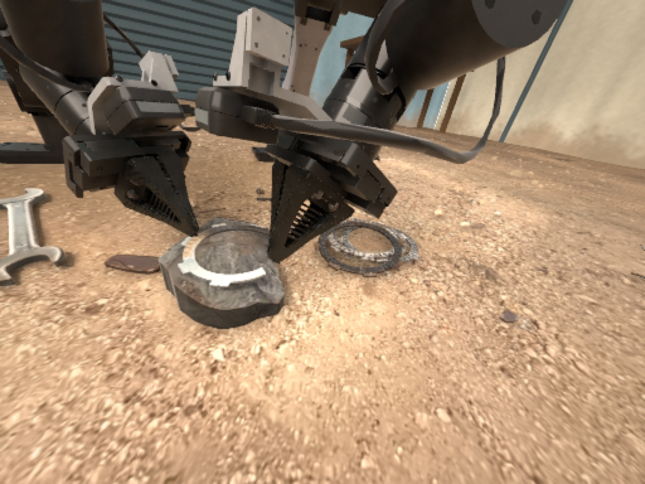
Input: Would the mottled clutch plate @ (388, 253) be more than 80 centimeters from the camera in this shot?
Output: No
Input: Can you see whether the silver open end wrench @ (24, 237) or the broken clutch plate @ (188, 264) is farther from the camera?
Output: The silver open end wrench
Input: Need depth of the brown broken fragment @ (150, 266) from the camera.
Output: 23.7 centimeters
Input: Depth ordering question: the surface at (460, 367) in front of the surface at (558, 319) relative to the camera?
Output: Yes
Input: How far does the surface at (625, 274) lie from the point of view of this shot?
Output: 34.4 centimeters
Input: Can you tell me whether the surface at (481, 188) or the surface at (371, 288) is closer to the camera?
Output: The surface at (371, 288)
